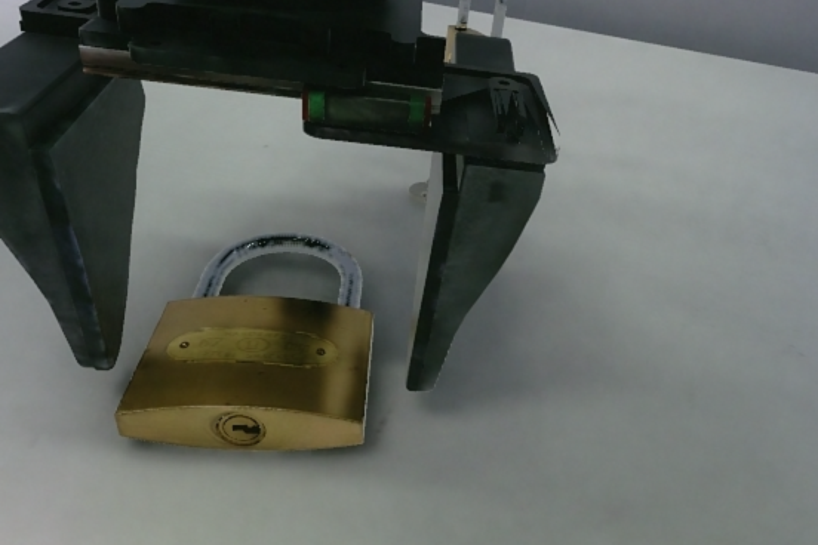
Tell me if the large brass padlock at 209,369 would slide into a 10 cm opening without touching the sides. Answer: yes
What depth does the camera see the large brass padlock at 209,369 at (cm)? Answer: 20.1 cm
